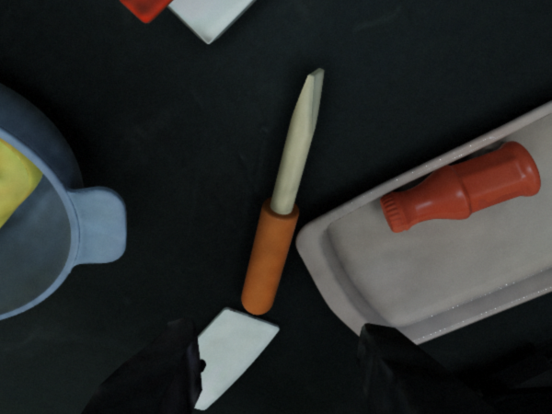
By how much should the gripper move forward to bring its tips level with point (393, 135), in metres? About 0.153 metres.
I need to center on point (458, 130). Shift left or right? Pretty sure it's right.
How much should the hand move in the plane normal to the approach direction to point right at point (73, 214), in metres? It's 0.074 metres left and 0.017 metres down.
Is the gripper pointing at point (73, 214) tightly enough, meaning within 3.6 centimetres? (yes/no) No
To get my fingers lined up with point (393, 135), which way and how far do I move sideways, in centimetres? Estimate: 6.6 centimetres right.
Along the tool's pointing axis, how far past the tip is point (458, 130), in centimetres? 15.6 centimetres from the fingertips.
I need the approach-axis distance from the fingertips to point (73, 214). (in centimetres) 8.2 centimetres forward.
